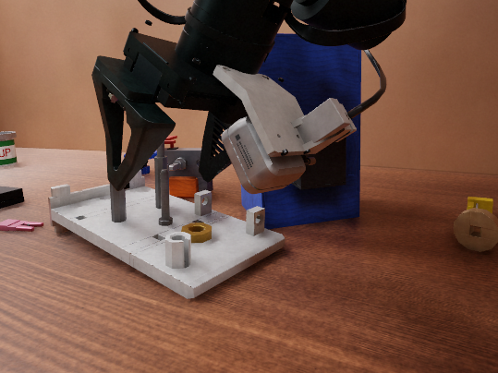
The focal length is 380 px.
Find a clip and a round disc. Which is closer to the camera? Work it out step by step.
Clip: at (9, 226), depth ~ 42.7 cm
Round disc: at (465, 238), depth ~ 34.4 cm
Comparison: 34.4 < 42.7
Answer: round disc
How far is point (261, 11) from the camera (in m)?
0.225
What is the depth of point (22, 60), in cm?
109.4
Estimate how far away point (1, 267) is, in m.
0.339
